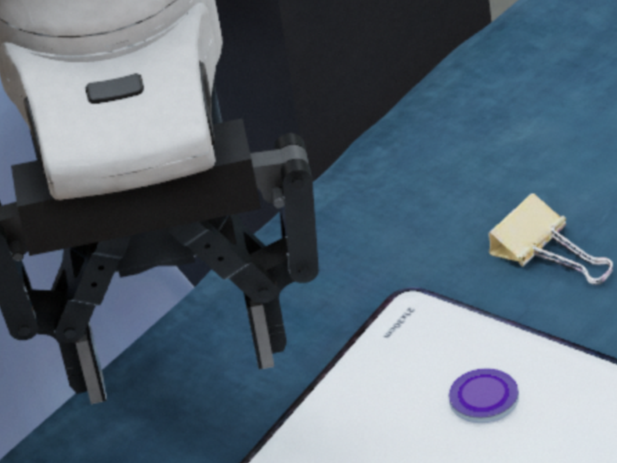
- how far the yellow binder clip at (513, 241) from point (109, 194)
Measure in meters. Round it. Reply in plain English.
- approx 0.4 m
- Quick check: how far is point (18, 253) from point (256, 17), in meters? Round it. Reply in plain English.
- Roughly 0.5 m.
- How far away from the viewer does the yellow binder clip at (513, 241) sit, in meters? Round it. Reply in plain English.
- I'd say 1.9 m.
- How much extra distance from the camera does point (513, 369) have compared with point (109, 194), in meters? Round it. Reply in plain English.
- 0.3 m farther.
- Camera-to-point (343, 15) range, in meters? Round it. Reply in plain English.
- The camera is 2.2 m from point (343, 15).
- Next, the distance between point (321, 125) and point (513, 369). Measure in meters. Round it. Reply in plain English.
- The distance is about 0.4 m.
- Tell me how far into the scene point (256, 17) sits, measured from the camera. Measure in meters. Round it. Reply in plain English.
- That's 2.2 m.
